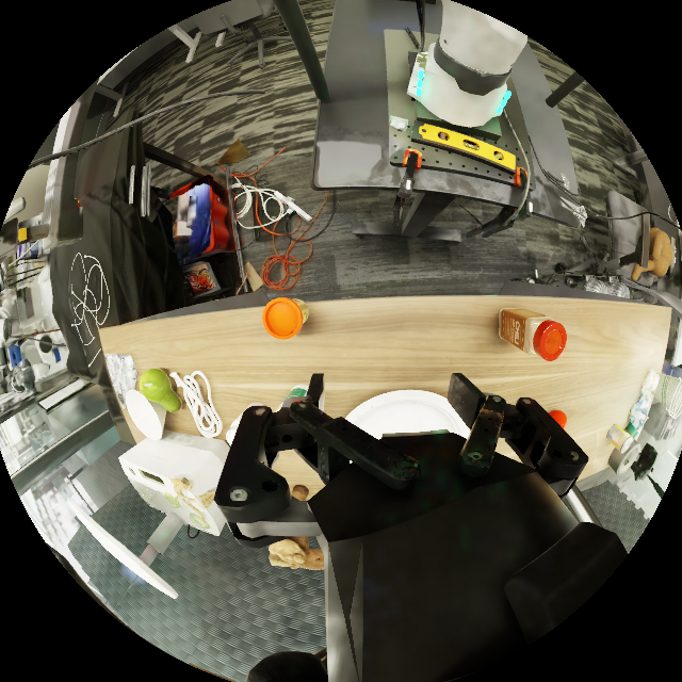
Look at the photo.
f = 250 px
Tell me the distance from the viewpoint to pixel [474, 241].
Maybe 1.187 m.
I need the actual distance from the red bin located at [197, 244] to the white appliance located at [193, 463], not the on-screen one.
Approximately 1.099 m.
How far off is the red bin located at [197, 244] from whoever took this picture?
It's 1.042 m away.
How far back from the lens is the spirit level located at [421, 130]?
The camera is 0.306 m from the spirit level located at [421, 130].
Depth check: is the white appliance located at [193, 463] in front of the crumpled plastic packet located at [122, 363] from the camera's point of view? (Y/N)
Y
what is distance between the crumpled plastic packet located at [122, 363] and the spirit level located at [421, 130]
About 0.781 m apart.
